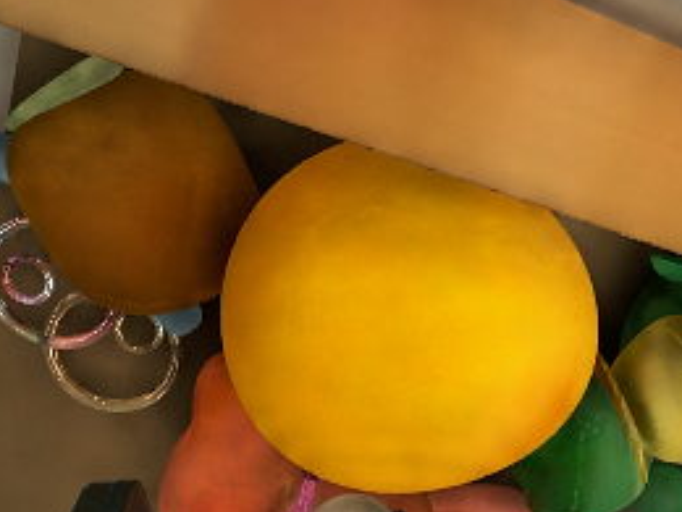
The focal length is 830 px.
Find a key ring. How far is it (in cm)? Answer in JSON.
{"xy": [59, 374], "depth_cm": 18.2}
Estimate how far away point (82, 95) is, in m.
0.139
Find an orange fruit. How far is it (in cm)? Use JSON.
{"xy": [481, 319], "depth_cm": 12.0}
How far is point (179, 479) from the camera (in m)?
0.171
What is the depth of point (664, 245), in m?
0.098
